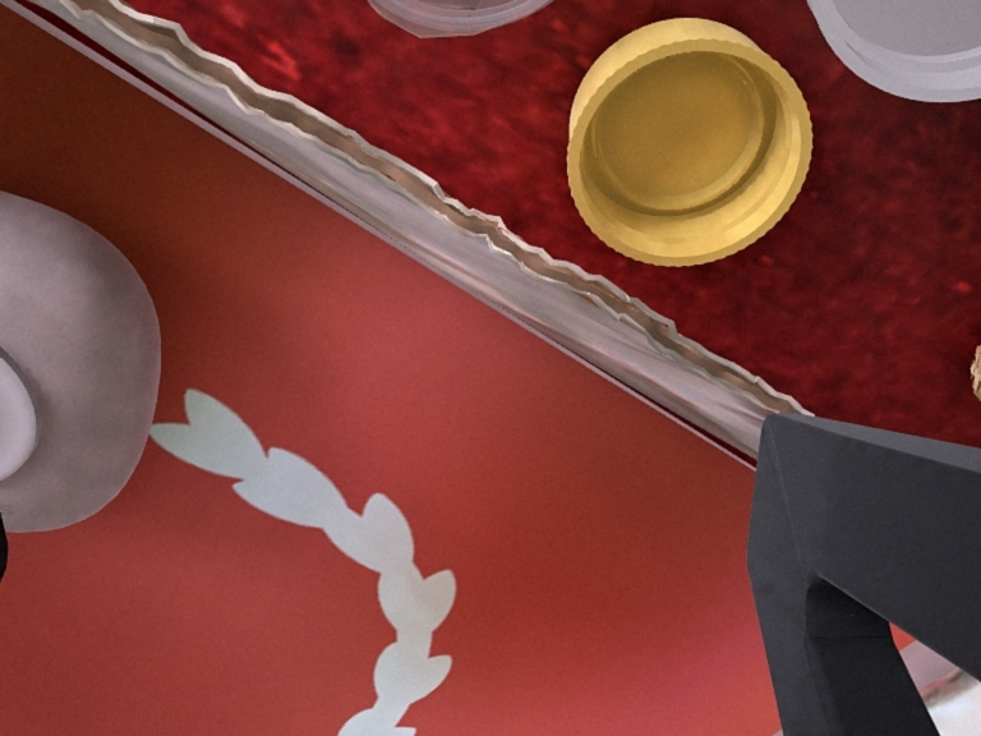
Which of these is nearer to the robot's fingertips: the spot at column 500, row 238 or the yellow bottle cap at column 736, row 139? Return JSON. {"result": "spot at column 500, row 238"}
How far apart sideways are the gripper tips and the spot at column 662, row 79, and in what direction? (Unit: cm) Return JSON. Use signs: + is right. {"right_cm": 3.3}
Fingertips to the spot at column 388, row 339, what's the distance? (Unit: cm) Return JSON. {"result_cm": 7.8}
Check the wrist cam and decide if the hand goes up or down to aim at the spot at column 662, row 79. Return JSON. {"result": "up"}
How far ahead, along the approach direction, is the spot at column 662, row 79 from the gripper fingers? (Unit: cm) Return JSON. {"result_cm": 6.9}
